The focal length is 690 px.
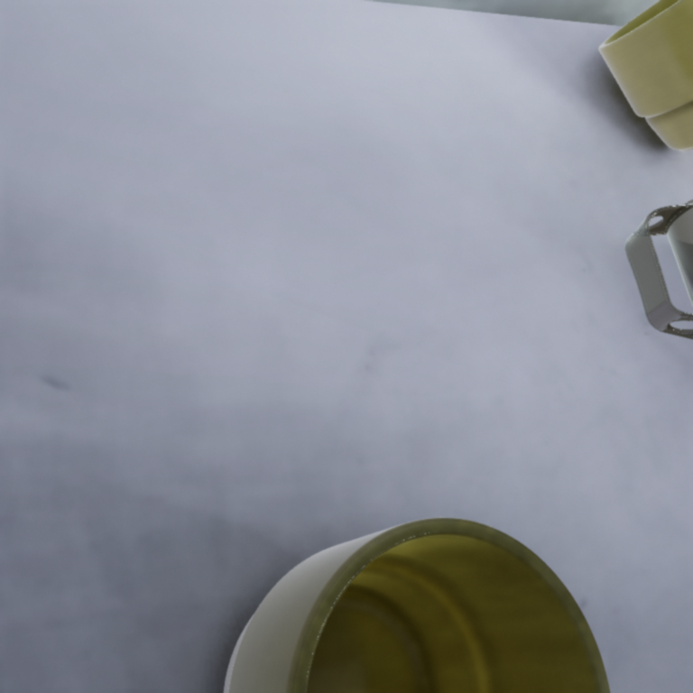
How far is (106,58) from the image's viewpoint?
10.49 inches

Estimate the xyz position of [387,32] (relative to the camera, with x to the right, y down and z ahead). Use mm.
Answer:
(20, -156, 343)

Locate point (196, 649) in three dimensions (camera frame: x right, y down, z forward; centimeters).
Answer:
(-4.4, 8.9, 20.3)

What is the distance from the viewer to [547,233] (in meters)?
0.34

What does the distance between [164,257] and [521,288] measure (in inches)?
6.35

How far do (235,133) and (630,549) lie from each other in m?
0.24

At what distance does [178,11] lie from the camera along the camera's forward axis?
290 millimetres

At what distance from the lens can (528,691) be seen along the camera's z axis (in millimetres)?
189

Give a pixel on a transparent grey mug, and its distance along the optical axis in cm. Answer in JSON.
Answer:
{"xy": [636, 256], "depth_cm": 34.7}

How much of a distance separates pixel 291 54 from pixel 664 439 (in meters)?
0.24

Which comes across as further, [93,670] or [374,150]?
[374,150]

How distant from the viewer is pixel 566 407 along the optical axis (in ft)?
0.99

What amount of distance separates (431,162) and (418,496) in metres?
0.16

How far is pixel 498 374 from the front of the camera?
0.955 feet

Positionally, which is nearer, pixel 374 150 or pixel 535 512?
pixel 535 512

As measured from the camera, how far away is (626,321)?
1.111 feet

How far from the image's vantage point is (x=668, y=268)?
36.9 centimetres

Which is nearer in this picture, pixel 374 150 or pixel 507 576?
pixel 507 576
